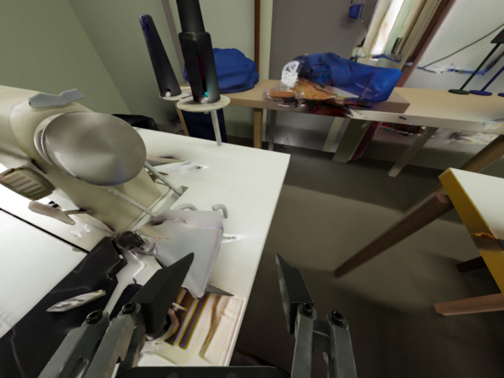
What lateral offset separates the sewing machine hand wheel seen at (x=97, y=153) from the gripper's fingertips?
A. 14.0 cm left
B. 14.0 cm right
A. 14.0 cm left

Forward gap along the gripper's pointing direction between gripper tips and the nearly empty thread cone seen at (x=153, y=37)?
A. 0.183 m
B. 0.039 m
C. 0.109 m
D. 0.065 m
A. 0.183 m

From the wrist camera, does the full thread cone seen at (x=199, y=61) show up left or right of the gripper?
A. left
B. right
A. left

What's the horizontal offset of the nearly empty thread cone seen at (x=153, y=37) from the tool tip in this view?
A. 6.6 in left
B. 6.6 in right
A. 6.6 in left

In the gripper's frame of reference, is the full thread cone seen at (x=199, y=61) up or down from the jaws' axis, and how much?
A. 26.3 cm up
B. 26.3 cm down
A. 26.3 cm up

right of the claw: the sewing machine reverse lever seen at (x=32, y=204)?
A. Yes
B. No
B. No

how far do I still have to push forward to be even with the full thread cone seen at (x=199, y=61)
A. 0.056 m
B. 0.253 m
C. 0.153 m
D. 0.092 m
C. 0.153 m

